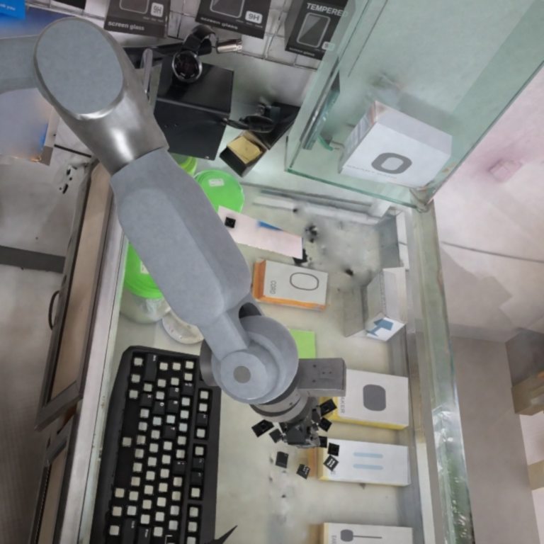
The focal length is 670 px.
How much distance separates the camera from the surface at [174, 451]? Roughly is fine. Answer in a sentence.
From the look of it, the surface at [174, 451] is 95 cm from the camera.
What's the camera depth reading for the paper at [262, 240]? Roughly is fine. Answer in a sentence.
In camera coordinates, the paper at [262, 240] has a depth of 116 cm.
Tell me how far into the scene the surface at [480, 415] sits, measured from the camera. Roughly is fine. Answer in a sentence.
From the look of it, the surface at [480, 415] is 221 cm from the camera.
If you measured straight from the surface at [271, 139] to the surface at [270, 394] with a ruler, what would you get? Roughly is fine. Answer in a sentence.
The real-world distance between the surface at [271, 139] and the surface at [270, 394] is approximately 68 cm.
